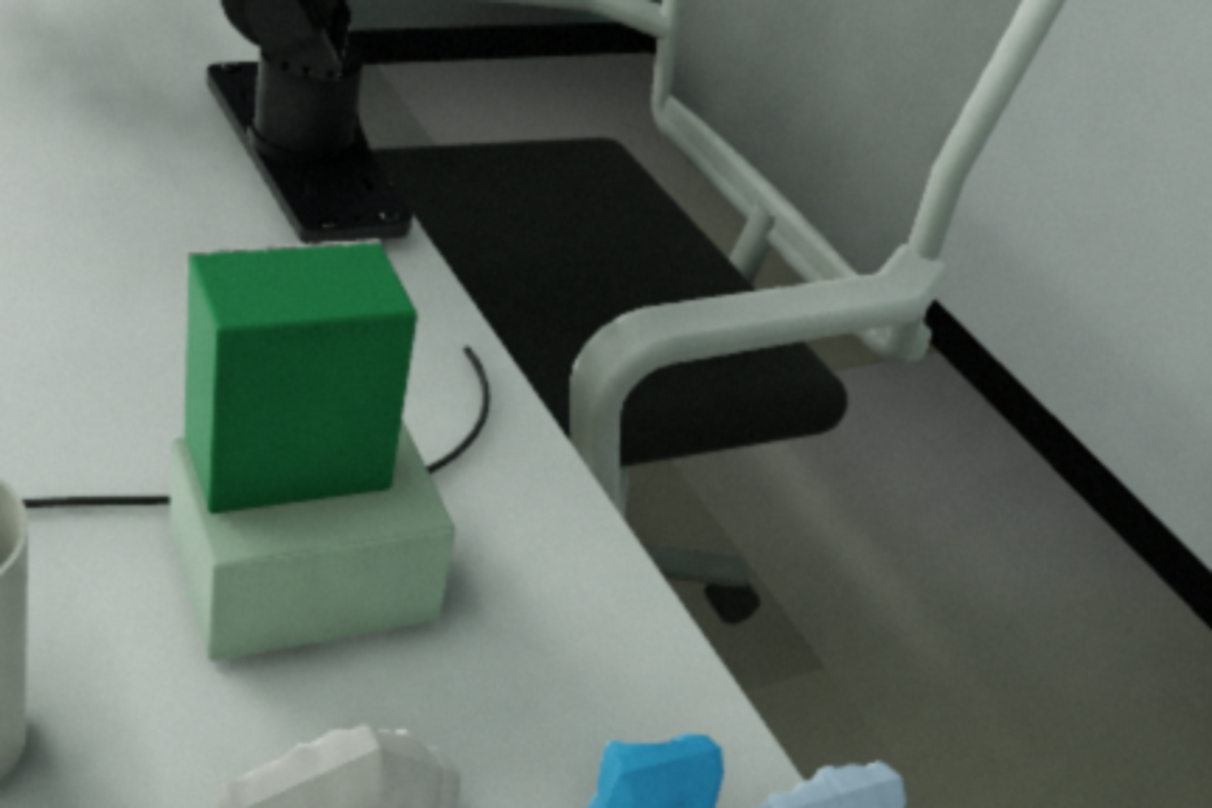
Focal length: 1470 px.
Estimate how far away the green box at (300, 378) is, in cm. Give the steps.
Real size ≈ 10.6 cm
Endpoints: (293, 244), (308, 498)
Size in pixels = √((308 - 293)² + (498 - 244)²) = 254 px
Distance = focal length · real size / size in pixels = 1470 · 10.6 / 254 = 61.3 cm
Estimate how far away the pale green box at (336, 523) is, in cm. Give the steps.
Real size ≈ 12.0 cm
Endpoints: (176, 552), (445, 505)
Size in pixels = √((445 - 176)² + (552 - 505)²) = 273 px
Distance = focal length · real size / size in pixels = 1470 · 12.0 / 273 = 64.6 cm
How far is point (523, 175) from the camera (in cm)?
148.3
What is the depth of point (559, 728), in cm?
63.8
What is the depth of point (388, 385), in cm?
59.6
